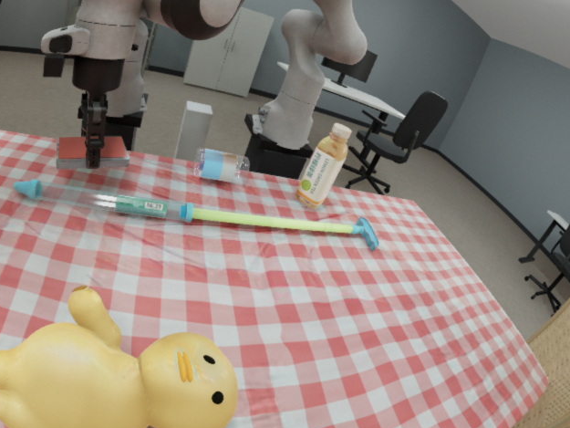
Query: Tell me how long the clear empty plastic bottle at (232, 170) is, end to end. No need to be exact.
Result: about 11 centimetres
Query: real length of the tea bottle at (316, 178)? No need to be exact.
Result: about 16 centimetres
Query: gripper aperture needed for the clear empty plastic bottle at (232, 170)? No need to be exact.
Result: about 6 centimetres
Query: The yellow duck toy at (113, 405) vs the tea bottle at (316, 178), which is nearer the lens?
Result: the yellow duck toy
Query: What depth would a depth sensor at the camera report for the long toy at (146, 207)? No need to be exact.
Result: about 44 centimetres
